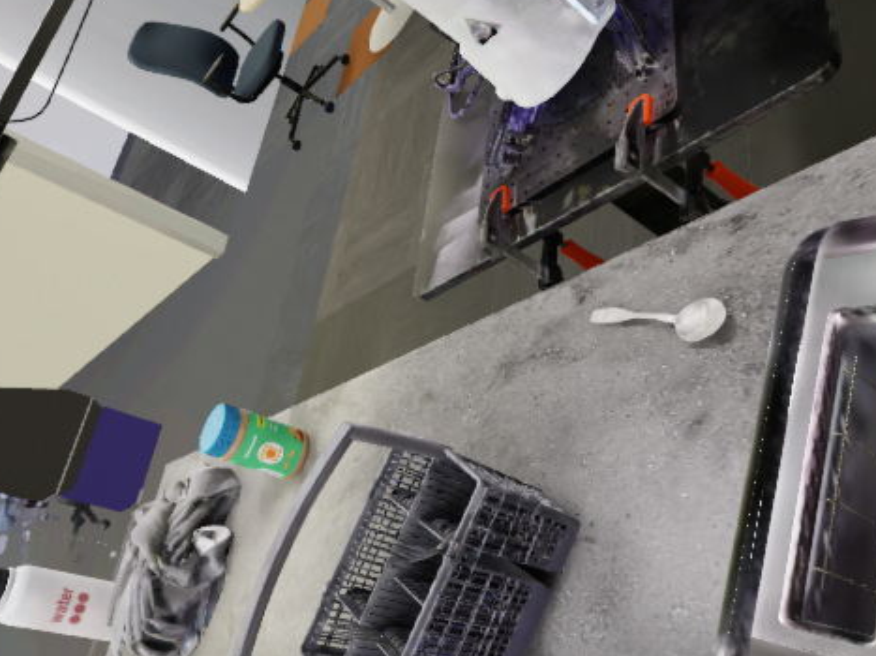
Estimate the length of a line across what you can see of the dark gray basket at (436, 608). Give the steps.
True span ~ 23.0 cm
Edges: (274, 539), (527, 648)
Apparent span = sqrt((527 - 274)**2 + (648 - 539)**2) = 275 px
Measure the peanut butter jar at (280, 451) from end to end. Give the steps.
True span ~ 10.3 cm
Edges: (236, 435), (305, 461)
Apparent span = sqrt((305 - 236)**2 + (461 - 435)**2) = 74 px
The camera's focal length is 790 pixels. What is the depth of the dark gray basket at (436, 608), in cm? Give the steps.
Distance = focal length * true span / apparent span = 790 * 23.0 / 275 = 66.1 cm
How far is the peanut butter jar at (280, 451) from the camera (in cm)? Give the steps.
Distance = focal length * true span / apparent span = 790 * 10.3 / 74 = 110.0 cm
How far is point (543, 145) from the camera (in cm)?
94.1
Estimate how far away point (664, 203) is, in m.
0.956
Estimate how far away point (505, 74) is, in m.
0.887
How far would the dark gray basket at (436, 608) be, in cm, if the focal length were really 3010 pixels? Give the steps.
Distance = focal length * true span / apparent span = 3010 * 23.0 / 275 = 251.7 cm
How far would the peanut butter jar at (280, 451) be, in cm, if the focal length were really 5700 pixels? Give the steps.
Distance = focal length * true span / apparent span = 5700 * 10.3 / 74 = 793.4 cm
